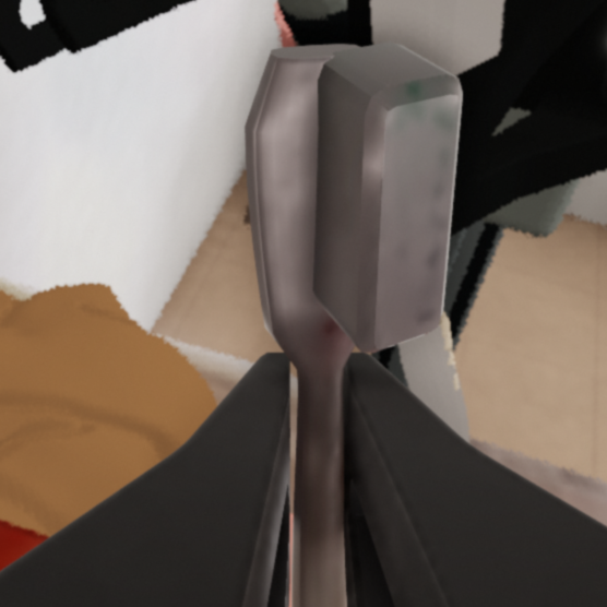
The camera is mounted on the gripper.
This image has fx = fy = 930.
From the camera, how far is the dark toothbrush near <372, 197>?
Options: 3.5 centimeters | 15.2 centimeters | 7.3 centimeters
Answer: 7.3 centimeters
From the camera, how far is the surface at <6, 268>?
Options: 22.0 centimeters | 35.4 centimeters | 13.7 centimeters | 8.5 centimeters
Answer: 13.7 centimeters
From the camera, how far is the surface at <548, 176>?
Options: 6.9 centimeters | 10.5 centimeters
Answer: 10.5 centimeters
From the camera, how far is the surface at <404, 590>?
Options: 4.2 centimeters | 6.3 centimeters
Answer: 6.3 centimeters
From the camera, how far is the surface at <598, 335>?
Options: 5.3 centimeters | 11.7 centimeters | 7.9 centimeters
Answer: 11.7 centimeters
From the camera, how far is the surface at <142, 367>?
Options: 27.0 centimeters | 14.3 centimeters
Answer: 14.3 centimeters
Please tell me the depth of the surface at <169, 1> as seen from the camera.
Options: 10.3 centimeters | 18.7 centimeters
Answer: 10.3 centimeters
